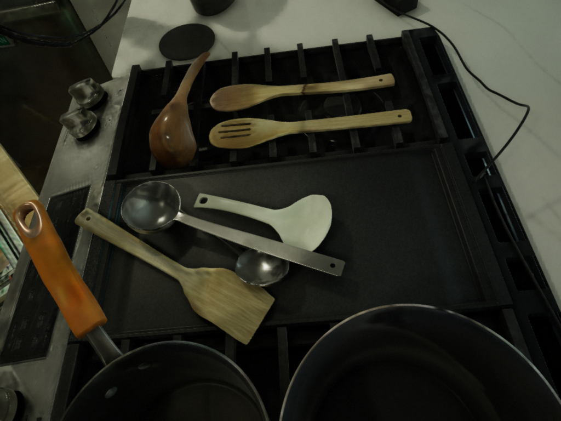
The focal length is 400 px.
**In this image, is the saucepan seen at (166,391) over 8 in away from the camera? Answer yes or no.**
Yes

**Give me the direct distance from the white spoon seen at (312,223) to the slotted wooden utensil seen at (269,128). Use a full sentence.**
The real-world distance between the white spoon seen at (312,223) and the slotted wooden utensil seen at (269,128) is approximately 6.9 in.

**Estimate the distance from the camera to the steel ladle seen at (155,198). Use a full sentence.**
The steel ladle seen at (155,198) sits 21.3 in from the camera.

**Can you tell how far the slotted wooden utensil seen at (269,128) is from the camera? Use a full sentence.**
Looking through the camera, the slotted wooden utensil seen at (269,128) is about 23.4 in away.

